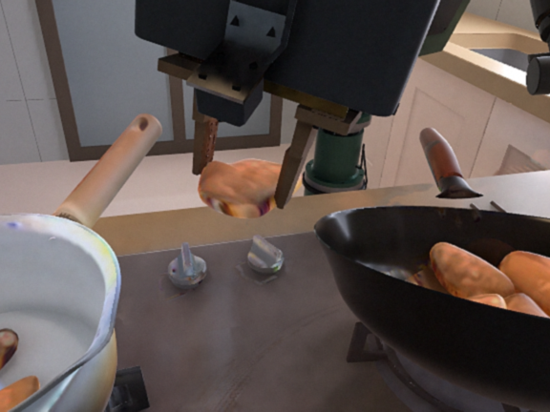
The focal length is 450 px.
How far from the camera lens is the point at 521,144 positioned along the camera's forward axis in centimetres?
128.7

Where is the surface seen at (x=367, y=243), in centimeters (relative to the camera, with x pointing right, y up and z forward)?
(8.8, -3.6, 43.3)

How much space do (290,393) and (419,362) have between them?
155mm

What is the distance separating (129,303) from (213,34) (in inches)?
13.22

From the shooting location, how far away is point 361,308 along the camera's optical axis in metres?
0.287

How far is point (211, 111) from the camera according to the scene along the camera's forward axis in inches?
7.82

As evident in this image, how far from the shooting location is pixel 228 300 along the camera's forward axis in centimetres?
47.7

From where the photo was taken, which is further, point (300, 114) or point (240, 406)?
point (240, 406)

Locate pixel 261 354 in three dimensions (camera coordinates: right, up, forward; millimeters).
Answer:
(-13, -139, 421)

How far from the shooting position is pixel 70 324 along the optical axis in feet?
1.182

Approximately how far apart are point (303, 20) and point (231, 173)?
99 millimetres

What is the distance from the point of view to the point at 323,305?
1.571ft

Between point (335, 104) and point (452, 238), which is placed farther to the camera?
point (452, 238)

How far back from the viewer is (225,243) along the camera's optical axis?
560 millimetres

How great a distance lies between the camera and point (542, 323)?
0.655 feet

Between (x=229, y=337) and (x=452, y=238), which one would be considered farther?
(x=452, y=238)

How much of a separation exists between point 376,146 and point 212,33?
1.974m
